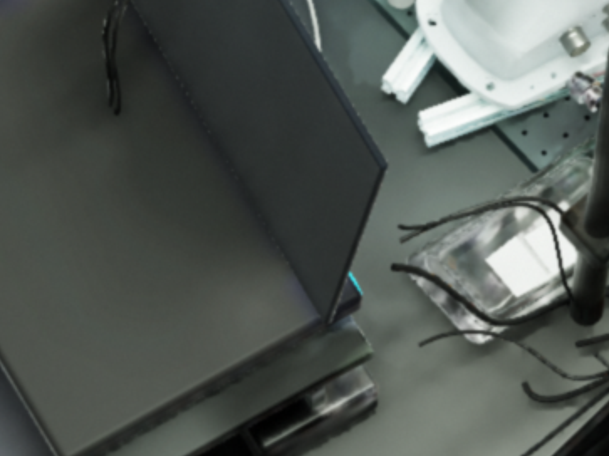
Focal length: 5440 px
Query: Please tell me the depth of the laptop riser at x=317, y=351 as seen from the camera.
Result: 4.60 m
Query: Distance of the point at x=577, y=339 from the lens?
Result: 4.72 m
Query: What's the depth to the open laptop at x=218, y=57?
Result: 4.56 m
Query: How much is the distance from the laptop riser at x=317, y=351 to the point at x=432, y=158?
Result: 0.27 m
